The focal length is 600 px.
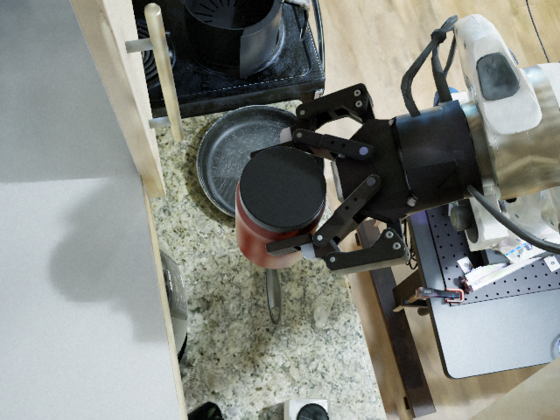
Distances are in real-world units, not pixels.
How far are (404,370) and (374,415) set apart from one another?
34.38 inches

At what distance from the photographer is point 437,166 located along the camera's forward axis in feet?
1.35

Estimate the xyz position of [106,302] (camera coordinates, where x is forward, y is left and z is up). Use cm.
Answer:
(55.1, 15.9, -8.5)

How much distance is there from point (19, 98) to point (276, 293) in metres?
0.65

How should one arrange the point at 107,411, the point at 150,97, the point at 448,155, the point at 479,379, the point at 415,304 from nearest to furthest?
1. the point at 448,155
2. the point at 107,411
3. the point at 150,97
4. the point at 415,304
5. the point at 479,379

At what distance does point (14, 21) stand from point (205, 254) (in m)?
0.68

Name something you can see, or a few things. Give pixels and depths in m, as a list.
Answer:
- air fryer basket (242,52): 1.224 m
- cabinet (124,71): 0.425 m

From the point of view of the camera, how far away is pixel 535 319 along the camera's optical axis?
135.9cm

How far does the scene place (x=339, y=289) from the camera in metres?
1.24

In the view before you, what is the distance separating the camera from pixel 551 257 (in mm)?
1396

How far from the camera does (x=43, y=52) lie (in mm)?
633

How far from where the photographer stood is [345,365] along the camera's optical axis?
1187mm

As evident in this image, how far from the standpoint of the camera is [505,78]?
0.38m

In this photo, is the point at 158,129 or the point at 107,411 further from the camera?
the point at 158,129

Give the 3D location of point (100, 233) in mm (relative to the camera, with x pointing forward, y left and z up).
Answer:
(572, 171, -22)

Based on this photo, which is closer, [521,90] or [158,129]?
[521,90]

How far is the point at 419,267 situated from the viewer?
139.4 cm

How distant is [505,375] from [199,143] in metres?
1.45
